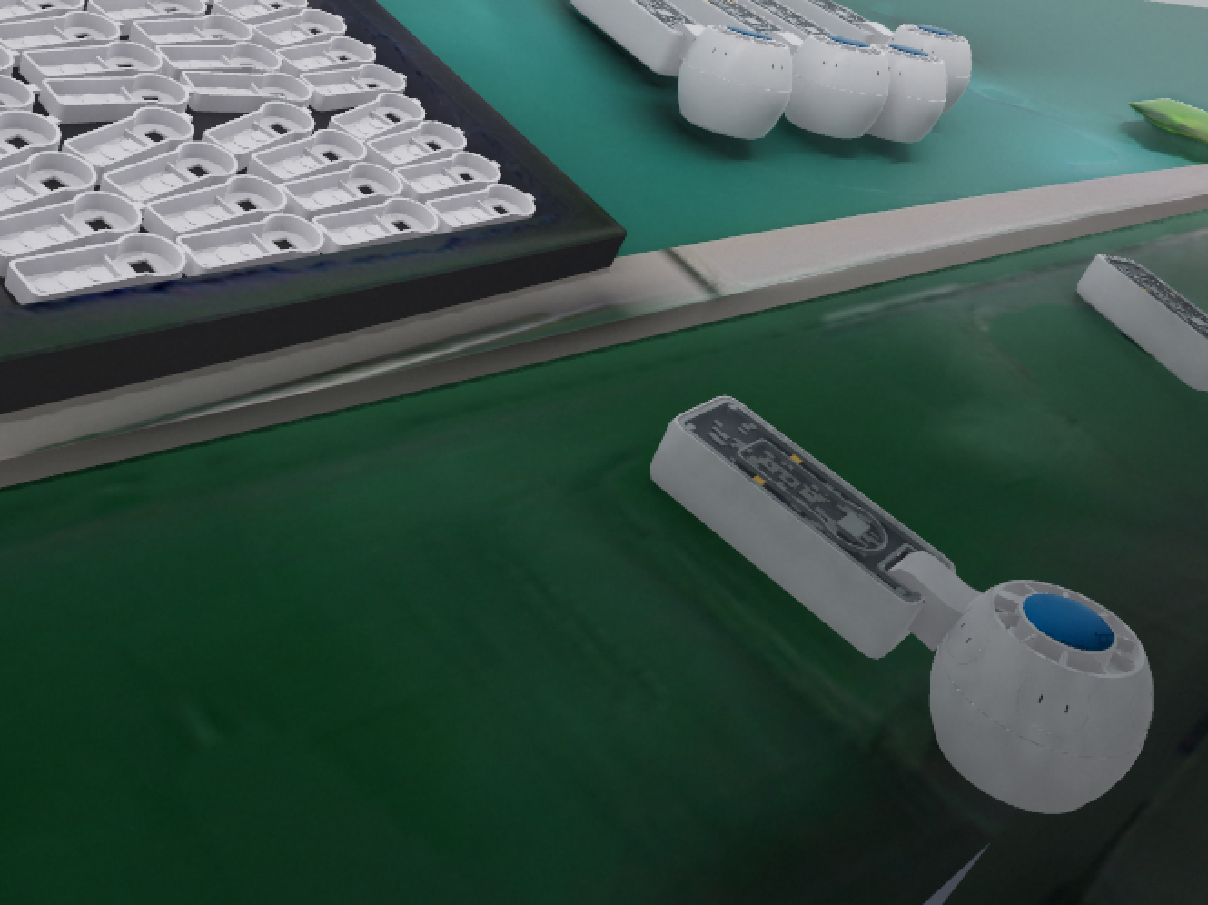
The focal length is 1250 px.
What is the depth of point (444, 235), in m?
0.459
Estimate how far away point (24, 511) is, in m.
0.328
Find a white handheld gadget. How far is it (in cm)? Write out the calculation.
Position in the image: (1027, 669)
Edges: (652, 479), (1140, 753)
Apparent size = sqrt((1140 - 652)**2 + (753 - 479)**2) = 560 px
True size ~ 16.8 cm
Depth = focal length * true size / apparent size = 1250 * 16.8 / 560 = 37.5 cm
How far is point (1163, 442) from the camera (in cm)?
63.5
